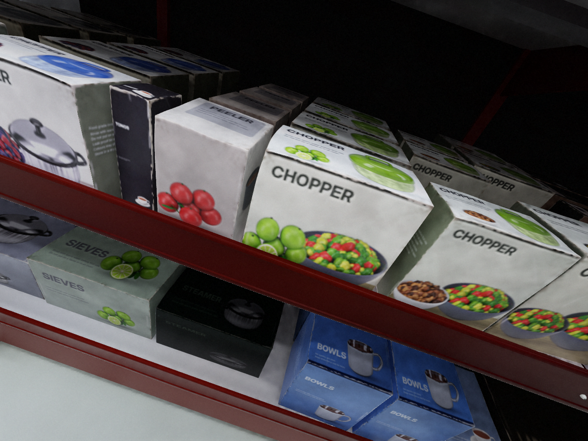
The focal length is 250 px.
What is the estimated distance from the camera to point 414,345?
23.7 centimetres

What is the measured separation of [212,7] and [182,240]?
2.285 ft

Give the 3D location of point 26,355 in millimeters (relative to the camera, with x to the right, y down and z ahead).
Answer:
(-522, 263, 485)

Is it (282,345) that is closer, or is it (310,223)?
(310,223)

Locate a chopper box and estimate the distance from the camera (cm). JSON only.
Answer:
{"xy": [311, 212], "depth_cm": 18.9}

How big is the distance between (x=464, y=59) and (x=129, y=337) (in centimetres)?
93.4

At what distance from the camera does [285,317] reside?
0.573m

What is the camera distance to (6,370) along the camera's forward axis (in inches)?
18.08

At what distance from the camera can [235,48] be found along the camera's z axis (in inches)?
26.22

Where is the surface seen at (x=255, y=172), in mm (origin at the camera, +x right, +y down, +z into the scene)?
(-34, -42, 215)

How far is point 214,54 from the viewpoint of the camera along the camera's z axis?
2.241ft

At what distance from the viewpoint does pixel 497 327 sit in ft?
0.798

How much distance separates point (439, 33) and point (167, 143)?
0.694m

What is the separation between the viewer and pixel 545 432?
1.507 ft

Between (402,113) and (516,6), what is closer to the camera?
(516,6)

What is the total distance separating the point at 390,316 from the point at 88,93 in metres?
0.304

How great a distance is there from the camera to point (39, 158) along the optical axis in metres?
0.216

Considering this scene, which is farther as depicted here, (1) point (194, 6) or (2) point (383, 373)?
(1) point (194, 6)
